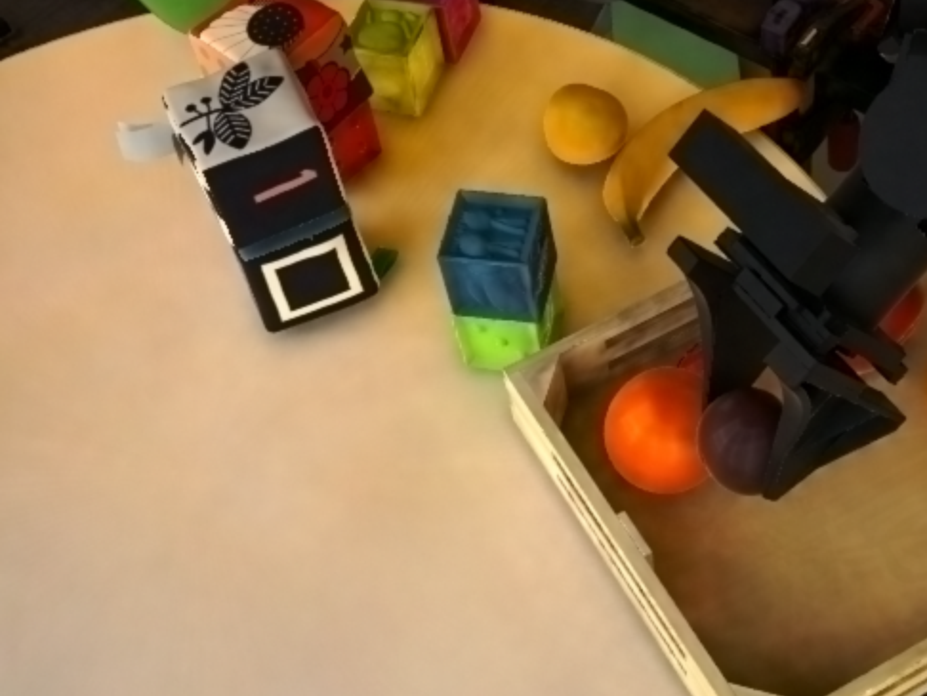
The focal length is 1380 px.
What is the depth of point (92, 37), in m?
1.101
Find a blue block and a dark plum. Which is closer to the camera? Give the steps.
Blue block: pixel (489, 254), depth ≈ 80.4 cm
Dark plum: pixel (748, 412), depth ≈ 67.9 cm
Comparison: 67.9 < 80.4
Answer: dark plum
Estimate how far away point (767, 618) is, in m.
0.777
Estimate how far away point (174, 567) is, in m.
0.832
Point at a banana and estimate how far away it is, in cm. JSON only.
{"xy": [653, 168], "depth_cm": 93.4}
